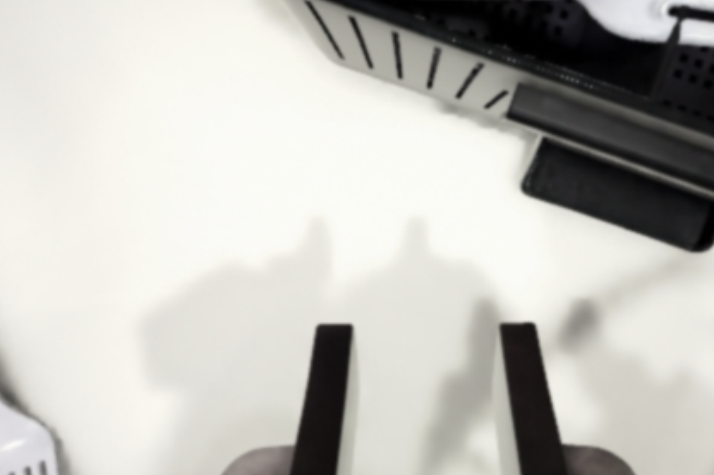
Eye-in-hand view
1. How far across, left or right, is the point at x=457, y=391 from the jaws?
1.3 centimeters right.
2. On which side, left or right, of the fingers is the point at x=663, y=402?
Right.
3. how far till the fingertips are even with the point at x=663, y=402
Around 7.3 centimeters.
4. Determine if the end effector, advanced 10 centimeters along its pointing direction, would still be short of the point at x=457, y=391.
No.
